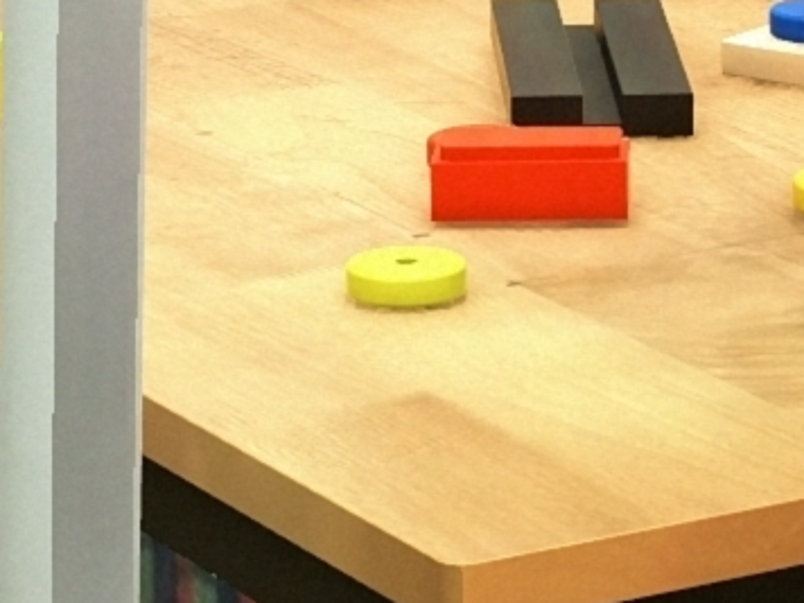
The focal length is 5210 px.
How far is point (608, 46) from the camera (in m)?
1.851
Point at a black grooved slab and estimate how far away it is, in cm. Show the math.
Position in the image: (635, 75)
Edge pixels: (496, 69), (684, 65)
Size in the image = √((684 - 496)² + (69 - 65)²) = 188 px
True size ≈ 6.9 cm
Distance from the camera = focal length · true size / size in the image = 5210 · 6.9 / 188 = 191.2 cm
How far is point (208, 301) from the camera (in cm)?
159.2
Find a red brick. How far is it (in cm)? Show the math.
Position in the image: (592, 188)
Edge pixels: (429, 173), (630, 173)
Size in the image = 630 - 429 = 201 px
True size ≈ 6.5 cm
Distance from the camera = focal length · true size / size in the image = 5210 · 6.5 / 201 = 168.5 cm
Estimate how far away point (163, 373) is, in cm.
151.8
